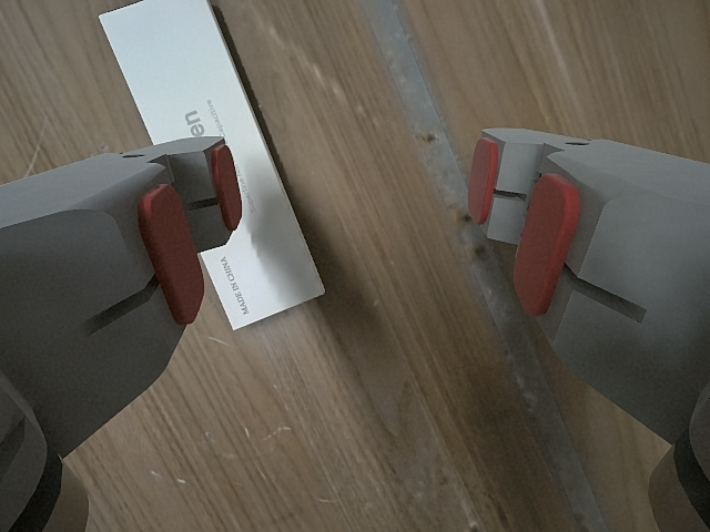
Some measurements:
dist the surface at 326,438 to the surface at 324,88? About 23.0 cm
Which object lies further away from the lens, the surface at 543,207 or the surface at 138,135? The surface at 138,135
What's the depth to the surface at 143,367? About 6.1 cm
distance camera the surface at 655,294 About 4.8 cm
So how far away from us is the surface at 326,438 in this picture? About 21.3 cm
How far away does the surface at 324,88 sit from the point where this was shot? About 19.9 cm
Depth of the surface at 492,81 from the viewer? About 20.6 cm
